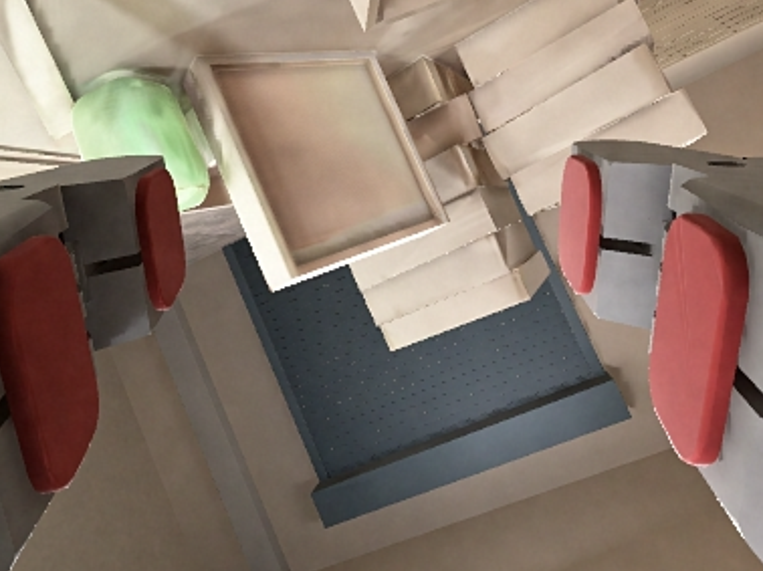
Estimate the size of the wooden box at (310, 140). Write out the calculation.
Physical size ≈ 20.4 cm
Opposite edges: (274, 54), (361, 257)
Size in the image = √((361 − 274)² + (257 − 54)²) = 221 px
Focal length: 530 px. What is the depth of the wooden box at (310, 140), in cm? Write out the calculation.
Distance from the camera = focal length × physical size ÷ size in the image = 530 × 20.4 ÷ 221 = 48.9 cm
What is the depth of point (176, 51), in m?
0.426
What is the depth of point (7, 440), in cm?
5.9
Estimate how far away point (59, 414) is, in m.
0.067
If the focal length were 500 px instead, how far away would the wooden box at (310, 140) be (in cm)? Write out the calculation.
Distance from the camera = focal length × physical size ÷ size in the image = 500 × 20.4 ÷ 221 = 46.2 cm
